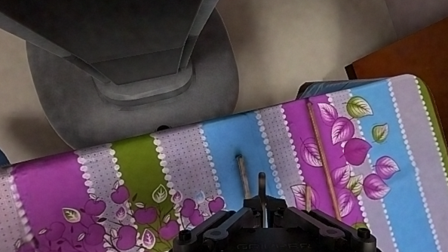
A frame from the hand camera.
From the wrist camera's point of view, how high or low is the brown wooden chopstick at column 324, row 161 relative to the gripper's aim? Give it in centimetres.
up: 0.5 centimetres

What's the forward offset of the brown wooden chopstick at column 324, row 161 from the fingertips along the tool axis?
A) 13.8 centimetres
B) 8.3 centimetres
A) 13.8 centimetres

